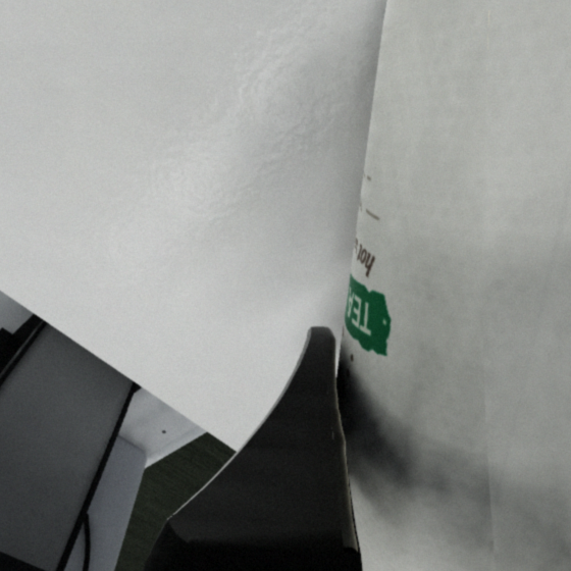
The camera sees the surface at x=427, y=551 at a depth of 8 cm.
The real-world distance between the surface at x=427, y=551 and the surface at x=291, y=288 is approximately 9 cm.
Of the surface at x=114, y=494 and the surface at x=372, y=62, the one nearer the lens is the surface at x=372, y=62.
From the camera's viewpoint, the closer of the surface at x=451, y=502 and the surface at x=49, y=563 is the surface at x=451, y=502.
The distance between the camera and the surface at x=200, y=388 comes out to 18 cm.
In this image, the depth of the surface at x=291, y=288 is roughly 15 cm.
